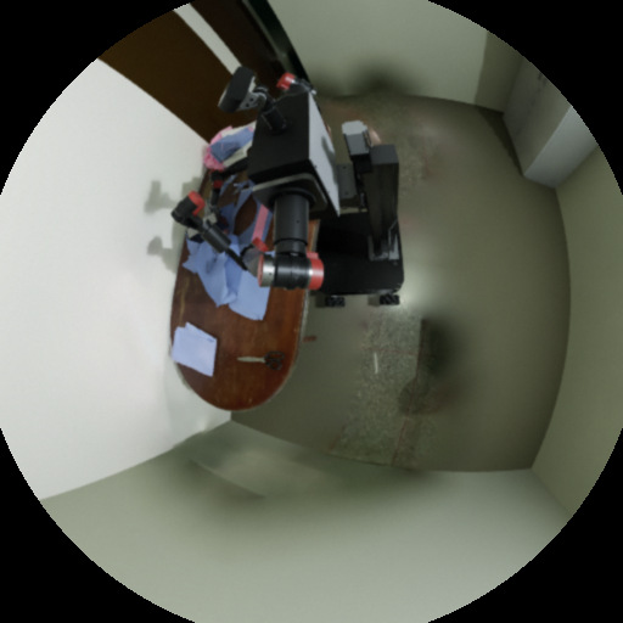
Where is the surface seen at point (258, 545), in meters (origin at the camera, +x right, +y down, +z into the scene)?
(-0.261, 1.155, 0.681)

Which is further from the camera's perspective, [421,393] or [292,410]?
[292,410]

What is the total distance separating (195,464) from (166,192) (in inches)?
71.68

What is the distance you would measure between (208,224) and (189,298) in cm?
77.2

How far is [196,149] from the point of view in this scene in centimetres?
117.8

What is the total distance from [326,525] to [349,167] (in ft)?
5.67

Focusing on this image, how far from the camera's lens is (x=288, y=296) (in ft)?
3.39

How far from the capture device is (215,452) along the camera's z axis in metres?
1.45

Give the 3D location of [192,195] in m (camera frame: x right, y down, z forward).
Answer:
(-0.341, -0.334, 0.539)

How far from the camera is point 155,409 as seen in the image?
1.19m

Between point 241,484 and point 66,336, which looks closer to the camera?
point 66,336

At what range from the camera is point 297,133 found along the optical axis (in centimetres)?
42.6

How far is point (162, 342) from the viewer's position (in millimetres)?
1255

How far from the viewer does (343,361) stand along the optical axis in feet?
5.69

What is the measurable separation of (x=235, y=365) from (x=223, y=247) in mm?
655

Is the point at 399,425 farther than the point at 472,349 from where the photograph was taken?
Yes

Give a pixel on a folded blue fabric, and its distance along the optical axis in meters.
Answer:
(186, 346), 1.205 meters

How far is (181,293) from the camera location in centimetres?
126.6
